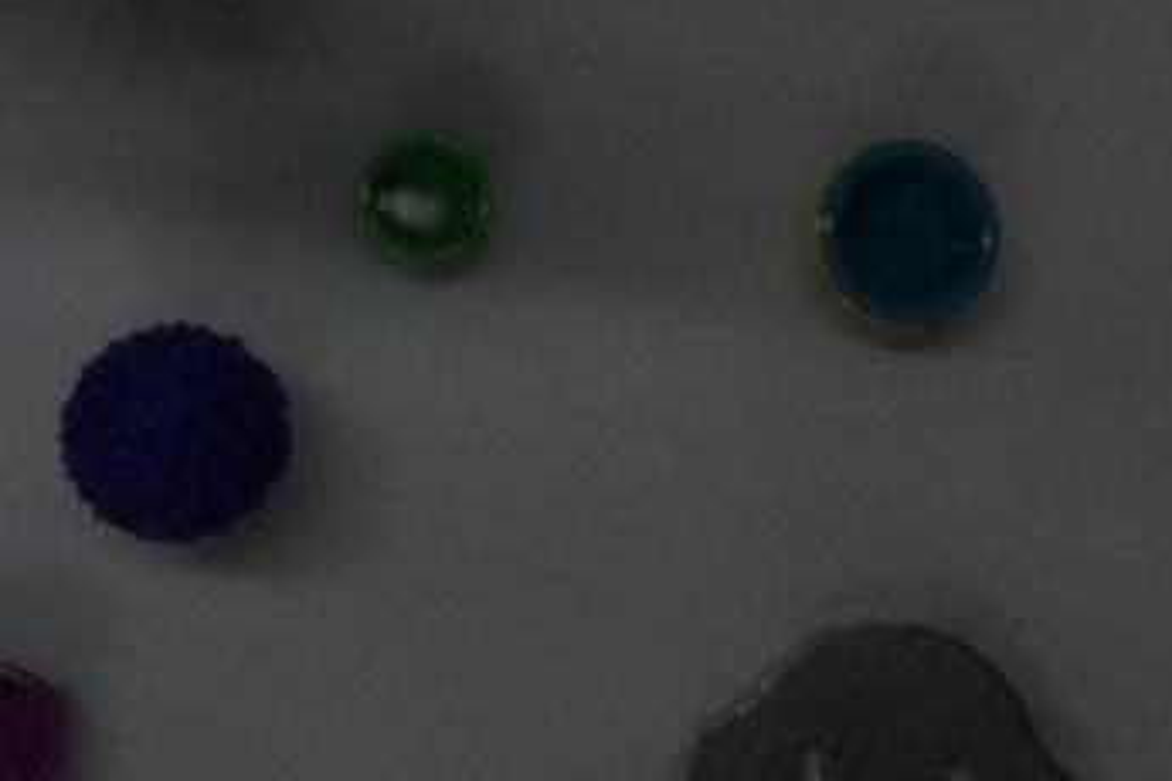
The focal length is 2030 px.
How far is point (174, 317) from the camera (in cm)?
85.7
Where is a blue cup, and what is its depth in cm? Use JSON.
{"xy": [864, 232], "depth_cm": 91.9}
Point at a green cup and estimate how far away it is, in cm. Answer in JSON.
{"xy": [392, 188], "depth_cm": 87.6}
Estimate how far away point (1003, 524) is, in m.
0.941
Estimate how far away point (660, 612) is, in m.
0.899
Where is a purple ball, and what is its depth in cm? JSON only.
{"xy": [140, 463], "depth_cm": 74.4}
